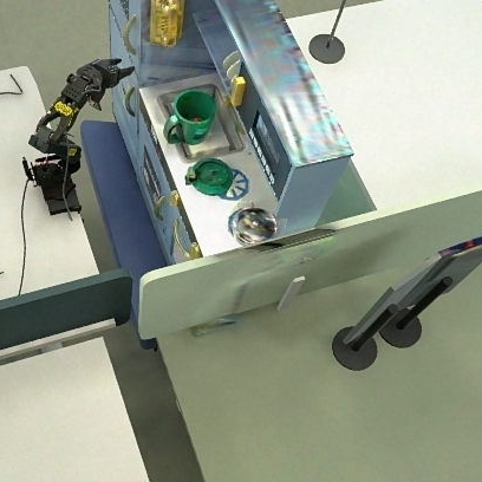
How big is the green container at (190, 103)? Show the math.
Real size ≈ 12.6 cm
Edges: (181, 141), (202, 91)
Size in pixels = sqrt((202 - 181)^2 + (141 - 91)^2) = 54 px
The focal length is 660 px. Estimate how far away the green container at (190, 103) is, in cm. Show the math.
Depth = focal length * real size / size in pixels = 660 * 12.6 / 54 = 154.0 cm
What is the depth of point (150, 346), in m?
1.917
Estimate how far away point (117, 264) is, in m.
1.963
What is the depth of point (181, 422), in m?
2.223
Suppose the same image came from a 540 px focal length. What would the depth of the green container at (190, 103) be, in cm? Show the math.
Depth = focal length * real size / size in pixels = 540 * 12.6 / 54 = 126.0 cm
